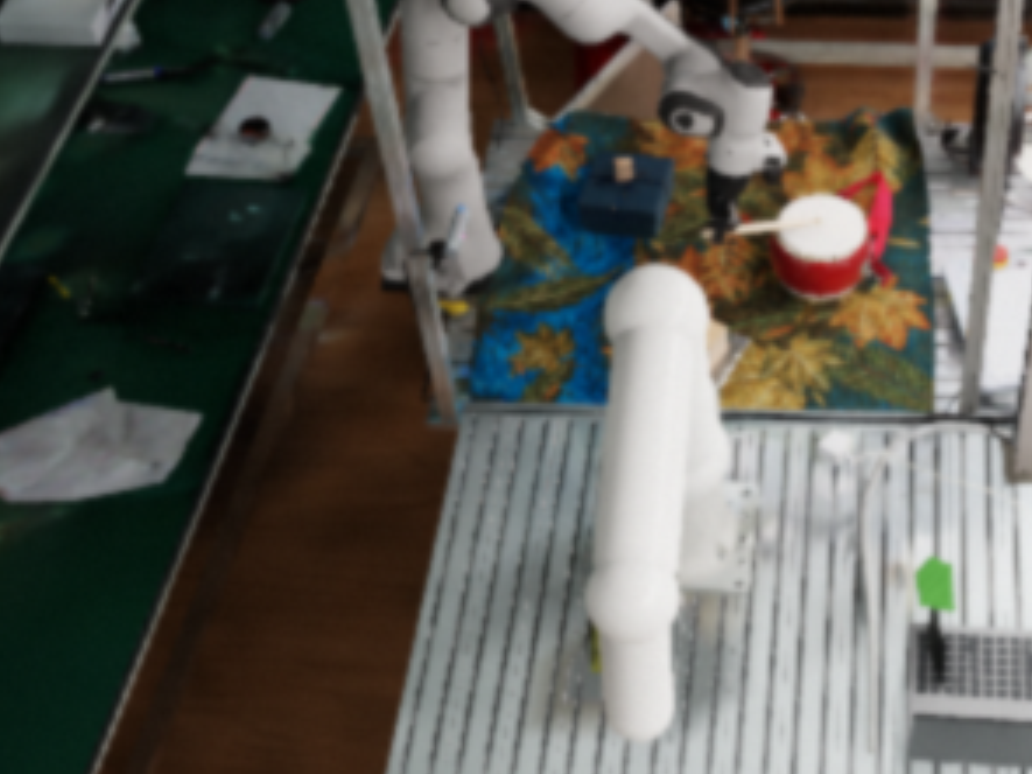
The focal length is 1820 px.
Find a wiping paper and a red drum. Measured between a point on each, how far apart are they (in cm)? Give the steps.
Wiping paper: pixel (141, 439), depth: about 318.8 cm
Red drum: pixel (834, 267), depth: about 317.1 cm
Difference across the image: about 124.8 cm
Depth difference = 318.8 - 317.1 = 1.7 cm
Straight-line distance = sqrt(difference across the image^2 + depth difference^2) = sqrt(124.8^2 + 1.7^2) = 124.8 cm
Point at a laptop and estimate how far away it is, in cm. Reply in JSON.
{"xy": [967, 698], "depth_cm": 260.8}
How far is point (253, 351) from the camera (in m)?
3.319
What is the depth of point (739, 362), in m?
3.168
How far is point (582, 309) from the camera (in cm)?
328.0
